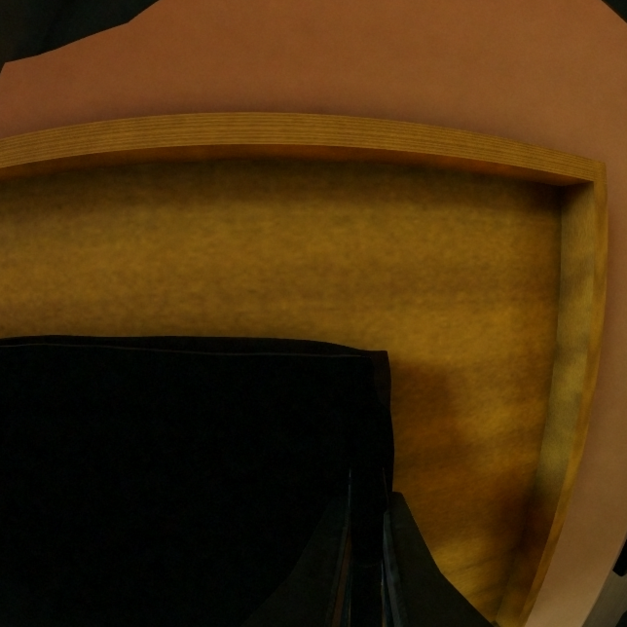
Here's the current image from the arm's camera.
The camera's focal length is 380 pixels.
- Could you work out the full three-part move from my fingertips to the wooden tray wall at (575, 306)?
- 7.6 centimetres right / 3.7 centimetres up / 5.0 centimetres forward.
